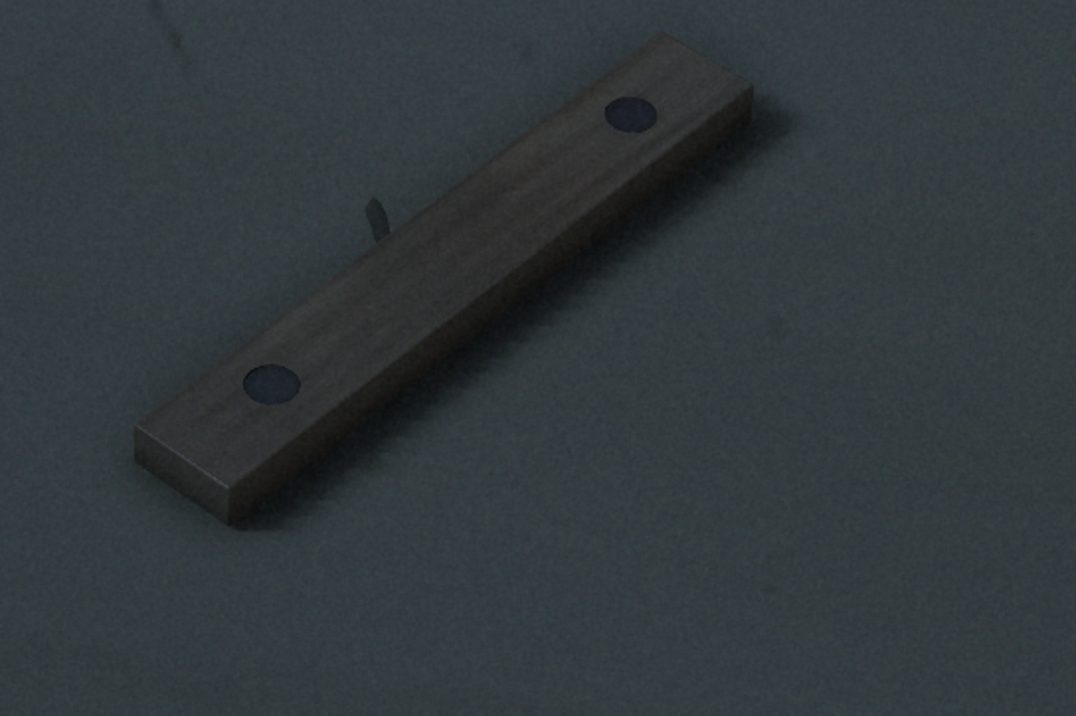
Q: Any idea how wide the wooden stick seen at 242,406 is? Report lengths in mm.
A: 19 mm
